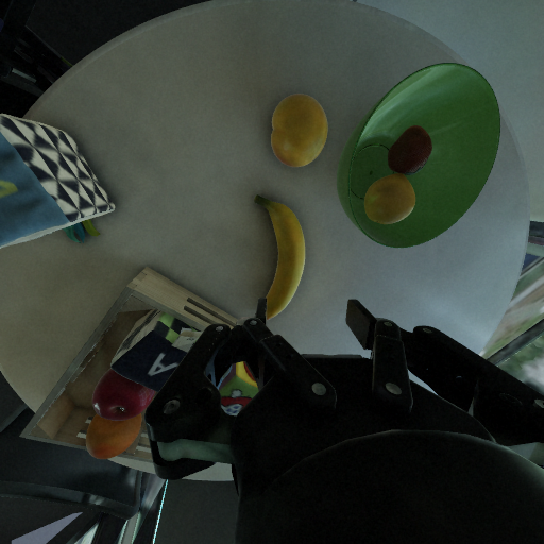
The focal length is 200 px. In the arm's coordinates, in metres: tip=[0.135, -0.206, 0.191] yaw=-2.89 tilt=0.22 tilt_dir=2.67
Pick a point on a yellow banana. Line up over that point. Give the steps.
Yellow banana: at (286, 269)
Spot straight below the gripper: (280, 261)
Gap right in the image ~ 0.006 m
Gap up in the image ~ -0.008 m
Image right, in the arm's axes = (cos(yaw), sin(yaw)) = (cos(-2.89), sin(-2.89)) = (-0.969, -0.249)
Image up, in the arm's axes = (-sin(yaw), cos(yaw)) = (0.249, -0.969)
Move = gap right * image right + gap up * image up = 0.006 * (-0.969, -0.249) + (-0.008) * (0.249, -0.969) = (-0.008, 0.006) m
Goal = tip + move = (0.135, -0.206) + (-0.008, 0.006) = (0.127, -0.200) m
Length of the move = sqrt((-0.008)**2 + 0.006**2) = 0.010 m
Lined up before moving (within 0.02 m)? 0.010 < 0.02, so yes
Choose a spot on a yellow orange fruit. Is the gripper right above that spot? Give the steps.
Yellow orange fruit: at (301, 121)
Spot straight below the gripper: (280, 261)
Gap right in the image ~ 0.009 m
Gap up in the image ~ 0.145 m
Image right, in the arm's axes = (cos(yaw), sin(yaw)) = (cos(-2.89), sin(-2.89)) = (-0.969, -0.249)
Image up, in the arm's axes = (-sin(yaw), cos(yaw)) = (0.249, -0.969)
Move = gap right * image right + gap up * image up = 0.009 * (-0.969, -0.249) + 0.145 * (0.249, -0.969) = (0.027, -0.143) m
Goal = tip + move = (0.135, -0.206) + (0.027, -0.143) = (0.162, -0.349) m
Length of the move = sqrt(0.027**2 + (-0.143)**2) = 0.146 m
Lined up (within 0.02 m)? 0.146 >= 0.02, so no
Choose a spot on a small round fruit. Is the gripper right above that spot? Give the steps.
Small round fruit: at (385, 194)
Spot straight below the gripper: (280, 261)
Gap right in the image ~ 0.117 m
Gap up in the image ~ 0.082 m
Image right, in the arm's axes = (cos(yaw), sin(yaw)) = (cos(-2.89), sin(-2.89)) = (-0.969, -0.249)
Image up, in the arm's axes = (-sin(yaw), cos(yaw)) = (0.249, -0.969)
Move = gap right * image right + gap up * image up = 0.117 * (-0.969, -0.249) + 0.082 * (0.249, -0.969) = (-0.093, -0.109) m
Goal = tip + move = (0.135, -0.206) + (-0.093, -0.109) = (0.042, -0.315) m
Length of the move = sqrt((-0.093)**2 + (-0.109)**2) = 0.143 m
Lined up (within 0.02 m)? 0.143 >= 0.02, so no
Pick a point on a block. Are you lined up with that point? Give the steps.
Block: at (40, 174)
Spot straight below the gripper: (280, 261)
Gap right in the image ~ -0.195 m
Gap up in the image ~ 0.100 m
Image right, in the arm's axes = (cos(yaw), sin(yaw)) = (cos(-2.89), sin(-2.89)) = (-0.969, -0.249)
Image up, in the arm's axes = (-sin(yaw), cos(yaw)) = (0.249, -0.969)
Move = gap right * image right + gap up * image up = -0.195 * (-0.969, -0.249) + 0.100 * (0.249, -0.969) = (0.214, -0.048) m
Goal = tip + move = (0.135, -0.206) + (0.214, -0.048) = (0.349, -0.254) m
Length of the move = sqrt(0.214**2 + (-0.048)**2) = 0.219 m
Lined up (within 0.02 m)? 0.219 >= 0.02, so no
